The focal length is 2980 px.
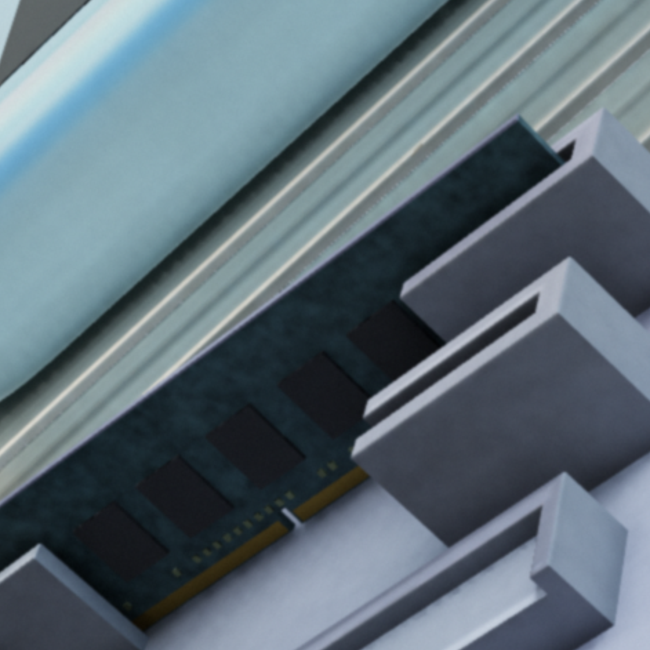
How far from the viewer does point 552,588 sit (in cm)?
33.5

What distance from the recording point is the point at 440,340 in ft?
1.34

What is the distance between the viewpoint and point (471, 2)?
1.911 feet

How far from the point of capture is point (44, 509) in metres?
0.44

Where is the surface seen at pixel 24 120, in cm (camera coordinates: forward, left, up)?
(59.8, 6.0, 4.1)

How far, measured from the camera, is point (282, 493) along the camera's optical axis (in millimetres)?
430

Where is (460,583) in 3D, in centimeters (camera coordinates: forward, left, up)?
(35.5, -1.6, -3.1)

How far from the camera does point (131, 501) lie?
17.23 inches

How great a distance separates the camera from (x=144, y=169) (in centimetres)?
60.0

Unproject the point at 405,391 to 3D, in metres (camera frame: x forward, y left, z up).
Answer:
(0.374, -0.010, -0.008)

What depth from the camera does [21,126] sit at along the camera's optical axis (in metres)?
0.60

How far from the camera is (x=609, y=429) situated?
14.23 inches
